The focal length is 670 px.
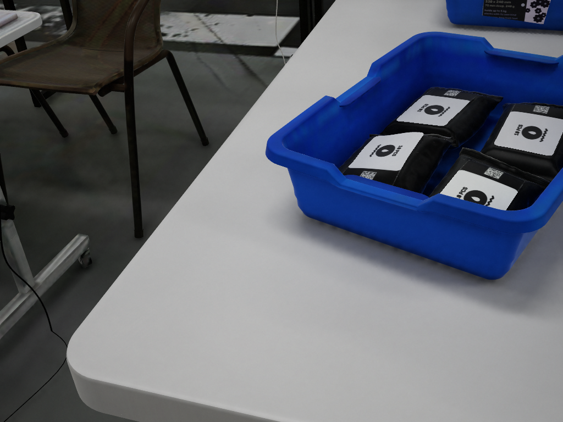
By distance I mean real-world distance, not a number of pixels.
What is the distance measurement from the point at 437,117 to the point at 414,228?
19.0cm

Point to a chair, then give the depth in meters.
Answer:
(126, 43), 1.684 meters

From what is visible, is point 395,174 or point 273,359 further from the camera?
point 395,174

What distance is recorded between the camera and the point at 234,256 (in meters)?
0.567

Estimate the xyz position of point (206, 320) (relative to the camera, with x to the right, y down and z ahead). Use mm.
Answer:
(-57, 83, 505)

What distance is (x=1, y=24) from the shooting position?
4.257ft

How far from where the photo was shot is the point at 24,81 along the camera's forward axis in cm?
176.3

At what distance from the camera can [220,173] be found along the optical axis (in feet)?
2.239

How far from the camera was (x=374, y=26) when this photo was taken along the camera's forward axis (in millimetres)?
1016

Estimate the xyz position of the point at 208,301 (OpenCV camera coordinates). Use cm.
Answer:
(-5.7, 7.1, 52.1)

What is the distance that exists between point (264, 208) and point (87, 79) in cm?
126.3

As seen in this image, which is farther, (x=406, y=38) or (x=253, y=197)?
(x=406, y=38)

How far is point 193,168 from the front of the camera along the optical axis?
7.226ft

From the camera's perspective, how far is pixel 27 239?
1.932 meters

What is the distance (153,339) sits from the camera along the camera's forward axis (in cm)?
49.1

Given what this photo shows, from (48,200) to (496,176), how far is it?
1776 millimetres

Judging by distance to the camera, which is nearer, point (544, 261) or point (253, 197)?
point (544, 261)

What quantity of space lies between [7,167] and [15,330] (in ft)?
2.803
